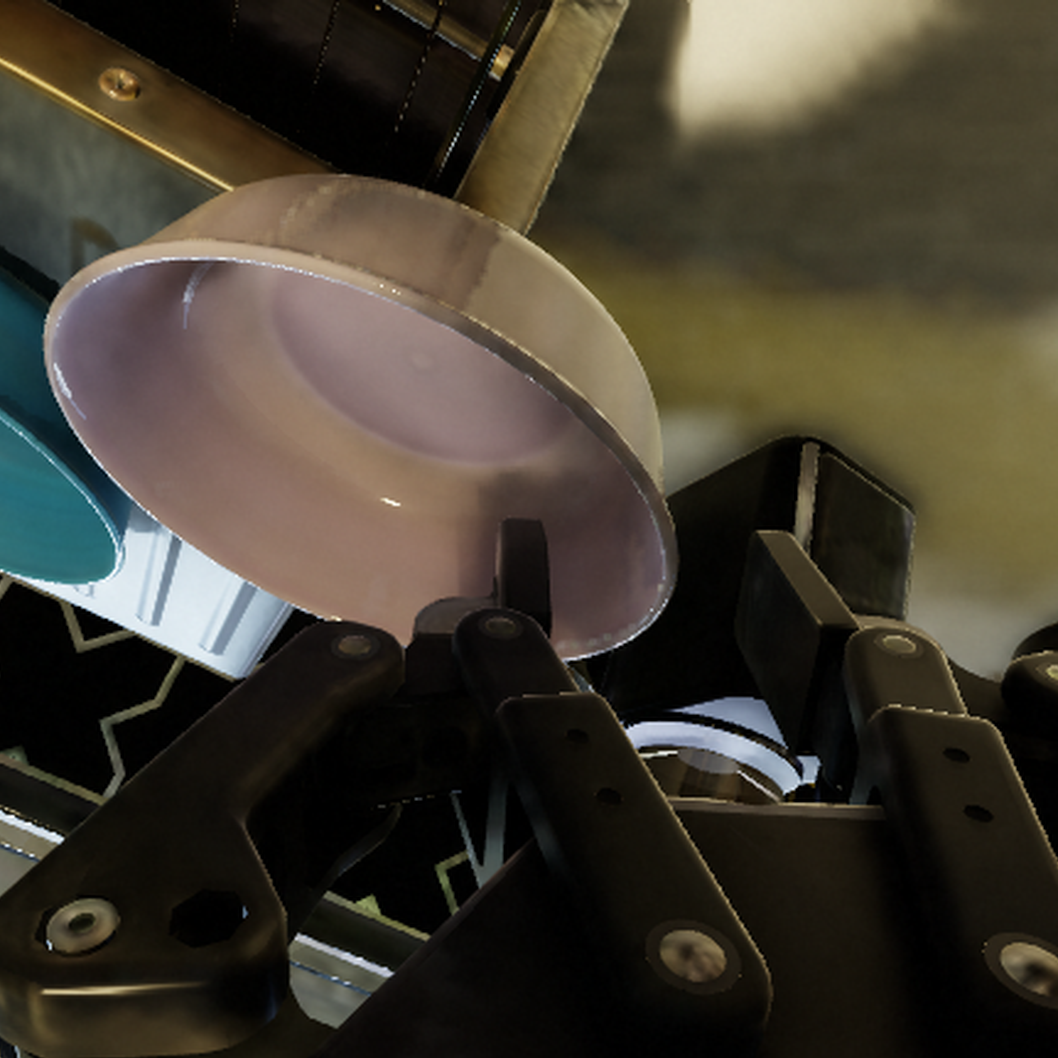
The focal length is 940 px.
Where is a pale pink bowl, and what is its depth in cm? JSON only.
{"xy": [285, 418], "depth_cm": 21.5}
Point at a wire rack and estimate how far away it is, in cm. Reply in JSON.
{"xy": [479, 74], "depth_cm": 24.0}
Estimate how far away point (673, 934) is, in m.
0.071
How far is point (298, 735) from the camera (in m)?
0.100
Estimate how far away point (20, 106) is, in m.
0.172
